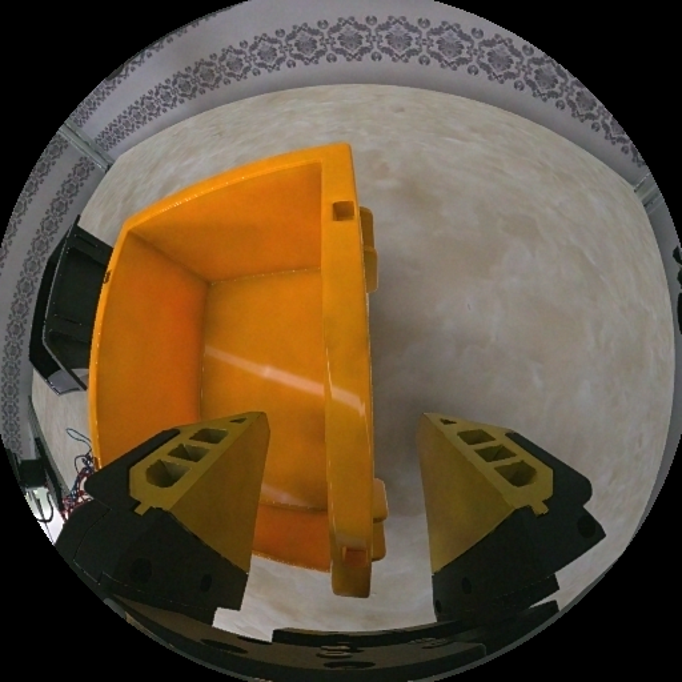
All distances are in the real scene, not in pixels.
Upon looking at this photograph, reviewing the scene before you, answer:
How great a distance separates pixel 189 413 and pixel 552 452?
227mm

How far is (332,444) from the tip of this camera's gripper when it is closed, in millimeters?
47

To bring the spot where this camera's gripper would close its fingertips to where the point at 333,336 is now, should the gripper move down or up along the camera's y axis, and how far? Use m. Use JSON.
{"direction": "up", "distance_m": 0.034}

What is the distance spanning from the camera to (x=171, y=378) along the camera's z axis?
114mm

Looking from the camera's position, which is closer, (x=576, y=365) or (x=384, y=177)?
(x=576, y=365)

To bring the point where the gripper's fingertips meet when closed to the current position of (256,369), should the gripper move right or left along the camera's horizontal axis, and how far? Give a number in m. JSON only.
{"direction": "left", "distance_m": 0.050}

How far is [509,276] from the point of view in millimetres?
123

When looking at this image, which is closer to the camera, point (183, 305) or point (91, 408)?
point (91, 408)

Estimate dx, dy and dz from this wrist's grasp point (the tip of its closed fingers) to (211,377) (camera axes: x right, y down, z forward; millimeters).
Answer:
(-84, -9, 45)

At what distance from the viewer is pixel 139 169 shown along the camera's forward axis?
0.797 ft

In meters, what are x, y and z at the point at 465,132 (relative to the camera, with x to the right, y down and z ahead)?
(0.119, -0.199, 0.149)

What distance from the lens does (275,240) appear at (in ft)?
0.36

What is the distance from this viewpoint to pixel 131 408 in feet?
0.27

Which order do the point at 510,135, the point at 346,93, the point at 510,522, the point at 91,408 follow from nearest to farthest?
the point at 510,522 → the point at 91,408 → the point at 510,135 → the point at 346,93

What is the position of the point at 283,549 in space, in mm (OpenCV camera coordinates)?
(-26, 93, 78)

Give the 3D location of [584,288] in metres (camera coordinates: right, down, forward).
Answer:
(0.177, -0.038, 0.111)

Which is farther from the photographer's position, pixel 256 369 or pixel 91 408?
pixel 256 369

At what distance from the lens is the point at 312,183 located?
0.07 metres

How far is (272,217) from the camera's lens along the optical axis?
0.09 m

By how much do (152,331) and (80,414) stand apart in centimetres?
25.8

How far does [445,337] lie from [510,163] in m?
0.18

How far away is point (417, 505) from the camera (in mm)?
109

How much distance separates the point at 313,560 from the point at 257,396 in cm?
9.2

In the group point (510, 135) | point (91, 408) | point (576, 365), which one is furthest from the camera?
point (510, 135)

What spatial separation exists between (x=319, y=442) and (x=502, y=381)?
107 mm

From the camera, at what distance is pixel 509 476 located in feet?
0.16

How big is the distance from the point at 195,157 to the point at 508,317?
1.185 feet
